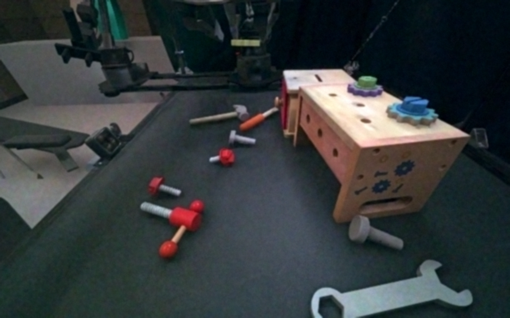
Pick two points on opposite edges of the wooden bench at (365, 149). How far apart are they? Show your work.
True size ≈ 20.0 cm
Endpoints: (333, 213), (392, 96)
Size in pixels = √((392 − 333)² + (213 − 96)²) = 131 px
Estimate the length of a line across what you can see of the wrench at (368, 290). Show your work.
True size ≈ 13.7 cm
Endpoints: (313, 296), (443, 284)
Size in pixels = √((443 − 313)² + (296 − 284)²) = 131 px
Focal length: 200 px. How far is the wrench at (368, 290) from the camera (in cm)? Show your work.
Depth = focal length × true size ÷ size in pixels = 200 × 13.7 ÷ 131 = 20.9 cm
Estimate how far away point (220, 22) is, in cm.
80.9
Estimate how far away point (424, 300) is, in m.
0.199
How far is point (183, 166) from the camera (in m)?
0.397
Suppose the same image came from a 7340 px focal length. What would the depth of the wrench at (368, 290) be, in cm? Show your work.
Depth = focal length × true size ÷ size in pixels = 7340 × 13.7 ÷ 131 = 767.6 cm
